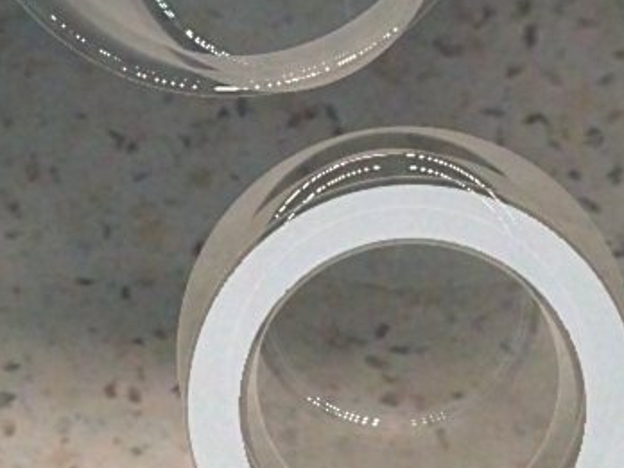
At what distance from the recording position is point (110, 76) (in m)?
0.165

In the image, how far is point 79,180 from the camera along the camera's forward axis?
16.6 centimetres

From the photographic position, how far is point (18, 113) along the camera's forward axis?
0.166m

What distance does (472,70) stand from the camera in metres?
0.163

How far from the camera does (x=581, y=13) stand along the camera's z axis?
0.161 meters

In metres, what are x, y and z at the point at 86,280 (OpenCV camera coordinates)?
(-0.032, 0.007, 0.167)

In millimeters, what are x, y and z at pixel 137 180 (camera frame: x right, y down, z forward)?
(-24, -7, 166)

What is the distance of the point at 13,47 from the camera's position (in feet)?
0.542

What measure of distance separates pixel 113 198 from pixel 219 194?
1.5 centimetres

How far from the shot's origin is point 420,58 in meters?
0.163

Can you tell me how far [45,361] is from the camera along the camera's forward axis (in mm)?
169
